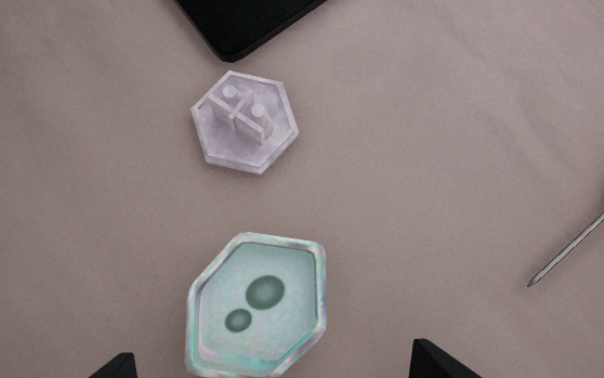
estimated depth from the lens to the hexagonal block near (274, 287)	13.8 centimeters.
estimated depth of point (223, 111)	16.9 centimeters.
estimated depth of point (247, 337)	13.6 centimeters.
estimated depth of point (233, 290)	13.7 centimeters.
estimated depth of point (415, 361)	10.5 centimeters.
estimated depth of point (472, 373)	8.7 centimeters.
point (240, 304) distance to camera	13.7 centimeters.
